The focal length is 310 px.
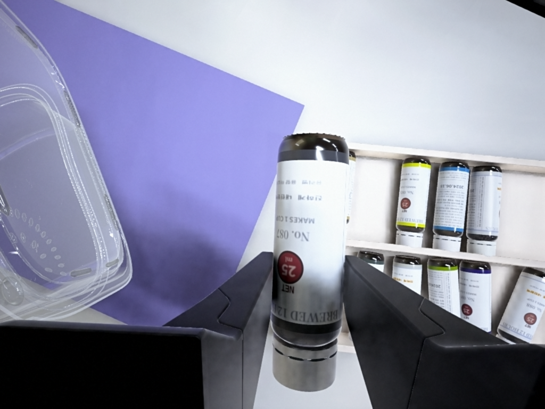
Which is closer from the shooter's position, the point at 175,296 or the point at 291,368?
the point at 291,368

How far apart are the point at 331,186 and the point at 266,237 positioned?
21.3cm

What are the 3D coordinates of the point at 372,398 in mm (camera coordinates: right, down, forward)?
(25, 49, 80)

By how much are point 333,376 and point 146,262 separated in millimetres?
248

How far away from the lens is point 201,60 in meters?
0.311

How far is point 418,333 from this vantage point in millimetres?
60

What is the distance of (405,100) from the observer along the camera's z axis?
0.304 meters

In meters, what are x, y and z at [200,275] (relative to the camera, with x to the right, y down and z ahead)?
(-0.069, 0.068, 0.302)

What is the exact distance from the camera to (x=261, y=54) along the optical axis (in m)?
0.310

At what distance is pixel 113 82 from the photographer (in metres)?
0.311

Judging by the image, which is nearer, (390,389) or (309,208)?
(390,389)

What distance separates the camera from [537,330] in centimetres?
29.2

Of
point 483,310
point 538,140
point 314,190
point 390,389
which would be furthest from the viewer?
point 538,140

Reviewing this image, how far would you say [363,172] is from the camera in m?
0.301

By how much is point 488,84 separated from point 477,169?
0.298ft

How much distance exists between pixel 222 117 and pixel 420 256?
0.757 ft

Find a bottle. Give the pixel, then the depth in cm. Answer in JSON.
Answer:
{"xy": [296, 240], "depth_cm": 9.6}

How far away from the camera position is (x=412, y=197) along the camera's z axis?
275 millimetres
